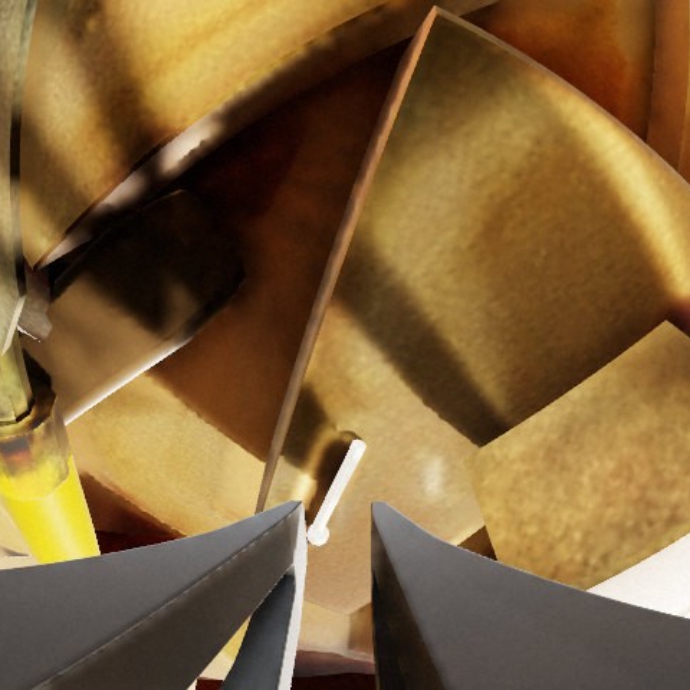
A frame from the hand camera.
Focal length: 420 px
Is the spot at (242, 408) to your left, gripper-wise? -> yes
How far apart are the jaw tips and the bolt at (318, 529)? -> Distance is 1.0 cm.
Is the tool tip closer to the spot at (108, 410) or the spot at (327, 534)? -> It's the spot at (327, 534) that's closer.
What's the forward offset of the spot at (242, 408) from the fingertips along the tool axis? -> Approximately 5.6 cm.
